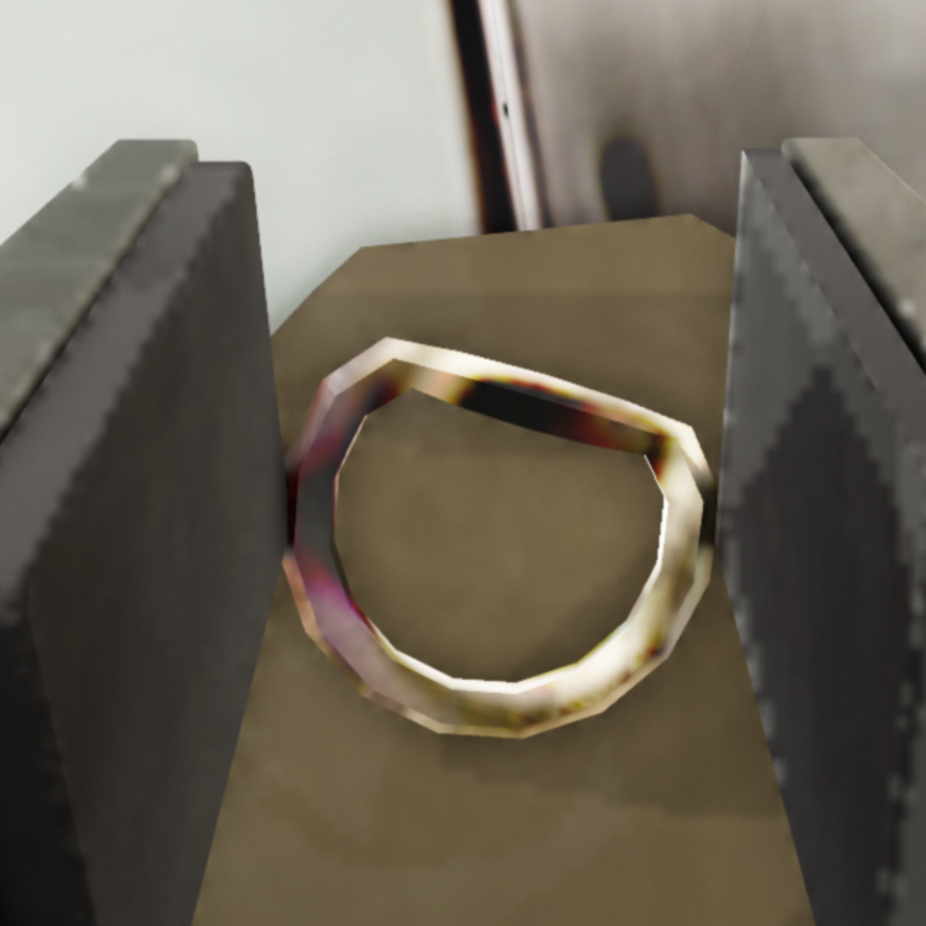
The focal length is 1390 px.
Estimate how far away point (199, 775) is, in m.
0.058
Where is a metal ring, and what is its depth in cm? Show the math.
Position in the image: (670, 467)
Opposite edges: (285, 487), (689, 617)
Apparent span = √((689 - 285)² + (617 - 487)²) = 424 px
Physical span ≈ 2.5 cm
Distance from the camera = focal length · physical span / apparent span = 1390 · 2.5 / 424 = 8.2 cm
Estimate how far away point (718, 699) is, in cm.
12.2
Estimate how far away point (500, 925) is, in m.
0.119
